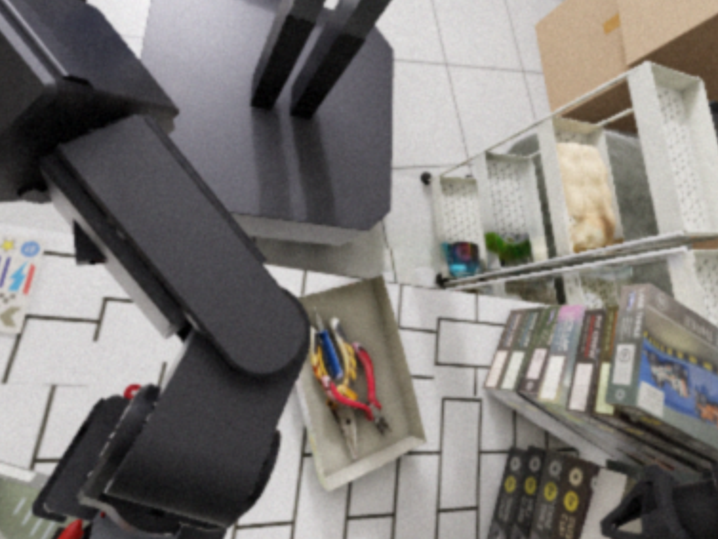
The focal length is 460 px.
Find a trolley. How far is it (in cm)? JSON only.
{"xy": [663, 96], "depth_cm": 97.4}
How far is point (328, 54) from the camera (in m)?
0.881
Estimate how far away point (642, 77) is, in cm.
88.9
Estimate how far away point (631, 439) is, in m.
0.579
